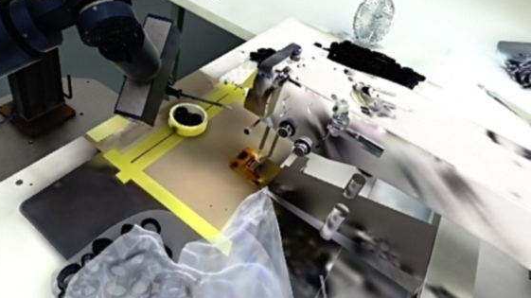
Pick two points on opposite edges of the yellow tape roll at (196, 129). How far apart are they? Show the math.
Physical size ≈ 8.6 cm
Edges: (168, 119), (207, 119)
Size in pixels = 207 - 168 = 39 px
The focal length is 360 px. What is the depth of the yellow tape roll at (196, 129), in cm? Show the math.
Depth = focal length × physical size / size in pixels = 360 × 8.6 / 39 = 79.4 cm
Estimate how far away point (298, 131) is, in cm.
60.0
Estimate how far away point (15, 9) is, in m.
0.370
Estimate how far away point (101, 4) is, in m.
0.361
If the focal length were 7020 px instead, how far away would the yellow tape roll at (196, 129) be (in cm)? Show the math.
Depth = focal length × physical size / size in pixels = 7020 × 8.6 / 39 = 1548.0 cm
